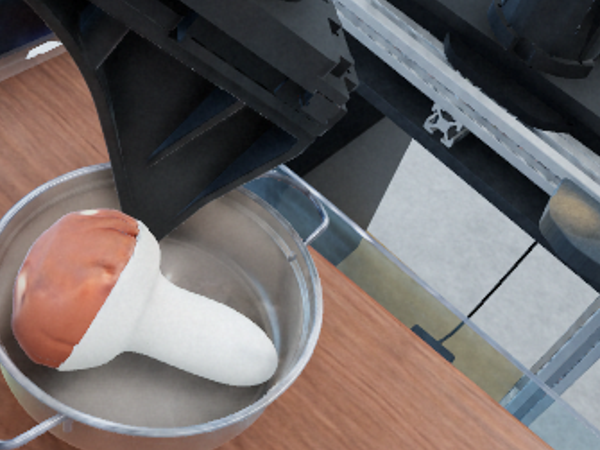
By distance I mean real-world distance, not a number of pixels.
- Any idea how far the spot at (x=163, y=69) is from the spot at (x=378, y=400)?
- Looks like 15.3 cm.
- Any idea how far the spot at (x=67, y=43) is from the spot at (x=291, y=443)?
- Looks like 15.9 cm.
- Any idea how far the spot at (x=489, y=2) is from the spot at (x=421, y=34)?
- Looks like 4.1 cm.
- For this photo, is the spot at (x=489, y=2) or the spot at (x=378, y=400) closer to the camera?
- the spot at (x=378, y=400)
- From where this photo was taken, how far away is the spot at (x=163, y=69)?
- Maybe 23.7 cm.
- By how much does the camera's distance to the spot at (x=421, y=34) exceed its distance to the spot at (x=214, y=276)?
- About 17.7 cm.
- between the spot at (x=67, y=43) and the spot at (x=291, y=443) which is further from camera
- The more distant is the spot at (x=291, y=443).
